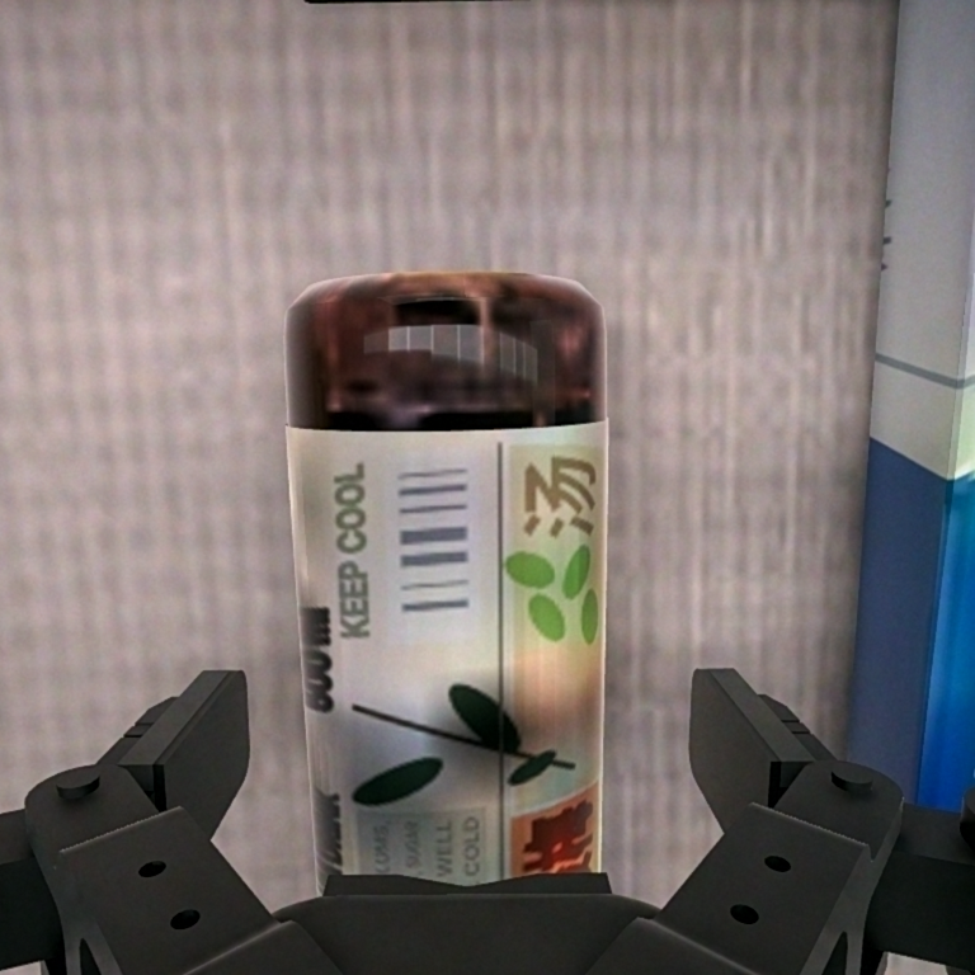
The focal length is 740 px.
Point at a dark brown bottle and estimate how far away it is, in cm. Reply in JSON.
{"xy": [451, 516], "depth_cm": 12.1}
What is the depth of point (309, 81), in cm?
17.0
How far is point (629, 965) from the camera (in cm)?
5.7
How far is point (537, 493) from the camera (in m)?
0.12
